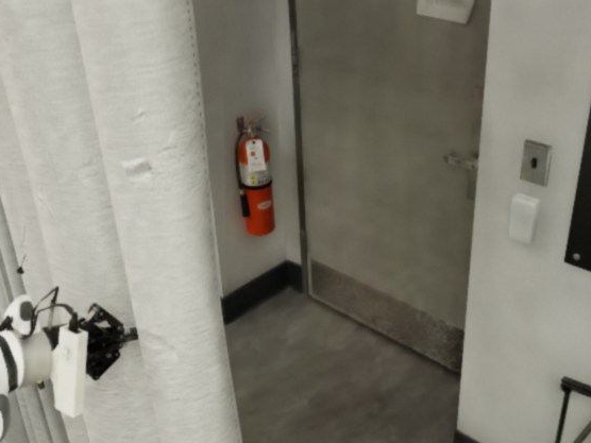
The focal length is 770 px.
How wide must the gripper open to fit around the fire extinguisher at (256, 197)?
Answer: 14 cm.
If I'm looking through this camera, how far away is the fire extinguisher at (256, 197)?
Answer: 317 cm.
